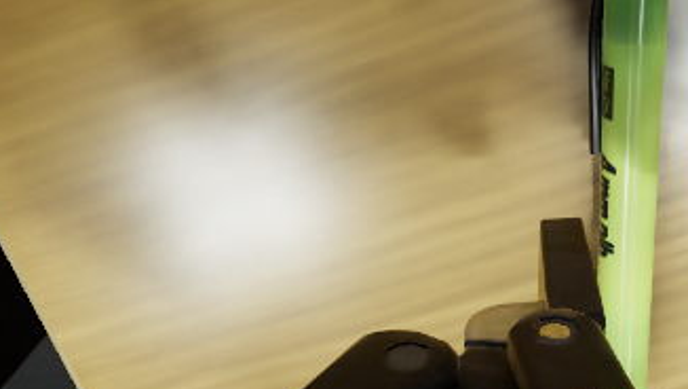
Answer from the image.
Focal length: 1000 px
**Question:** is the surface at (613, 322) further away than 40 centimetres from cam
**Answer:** no

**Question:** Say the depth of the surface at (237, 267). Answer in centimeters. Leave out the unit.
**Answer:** 24.1

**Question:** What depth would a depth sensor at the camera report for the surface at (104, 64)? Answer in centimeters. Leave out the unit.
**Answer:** 22.7

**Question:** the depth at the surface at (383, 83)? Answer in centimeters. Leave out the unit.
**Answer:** 22.0

